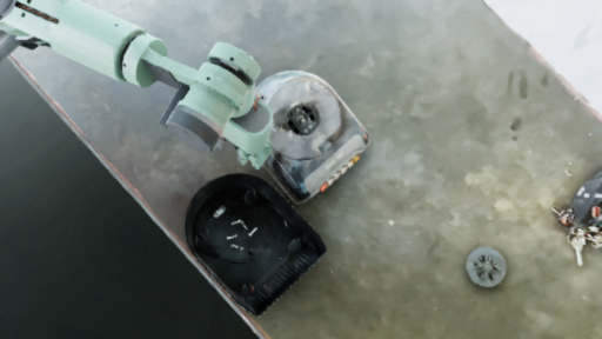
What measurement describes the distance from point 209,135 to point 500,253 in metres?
0.605

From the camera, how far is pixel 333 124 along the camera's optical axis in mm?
1432

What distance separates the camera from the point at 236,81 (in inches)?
40.97

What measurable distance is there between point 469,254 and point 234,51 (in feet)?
1.910

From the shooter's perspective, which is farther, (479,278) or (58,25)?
(479,278)

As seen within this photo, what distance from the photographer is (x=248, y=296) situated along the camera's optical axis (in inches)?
56.30

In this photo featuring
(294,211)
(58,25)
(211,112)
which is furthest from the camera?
(294,211)

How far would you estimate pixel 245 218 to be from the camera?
1466 millimetres

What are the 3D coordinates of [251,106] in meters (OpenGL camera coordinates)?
(-0.058, 0.073, -1.172)

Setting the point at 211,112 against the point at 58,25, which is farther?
the point at 58,25

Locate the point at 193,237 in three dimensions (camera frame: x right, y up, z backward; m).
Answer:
(-0.154, -0.097, -1.455)

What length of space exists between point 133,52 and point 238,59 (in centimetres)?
11.6

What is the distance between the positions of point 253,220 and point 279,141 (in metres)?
0.131

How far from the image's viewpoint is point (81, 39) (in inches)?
42.91

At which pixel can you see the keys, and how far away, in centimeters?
(590, 198), 148.6 centimeters

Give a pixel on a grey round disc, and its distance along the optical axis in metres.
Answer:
(483, 263), 1.467 metres

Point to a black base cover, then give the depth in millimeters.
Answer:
(287, 254), 1455 millimeters

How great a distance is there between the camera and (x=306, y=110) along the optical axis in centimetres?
143.4

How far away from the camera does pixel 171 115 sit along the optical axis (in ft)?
3.411

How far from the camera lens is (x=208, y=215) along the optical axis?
1.466 m
